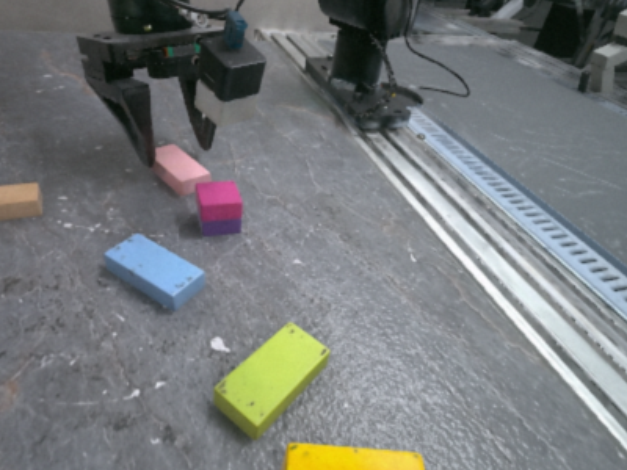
From the camera's point of view, is the pink wood block seen at x=168, y=162 or the lime green wood block seen at x=268, y=389 farther away?

pink wood block

How far back from the lens is the blue wood block seen at x=146, y=273, in centimetres? Digits only.

25.8

how far is it the spot at x=351, y=279 to the spot at x=198, y=30
[centimetres] Digits only.

22.4

What's the camera's distance to the magenta wood cube seen at x=223, y=199, in centimetres? Digits only.

30.5

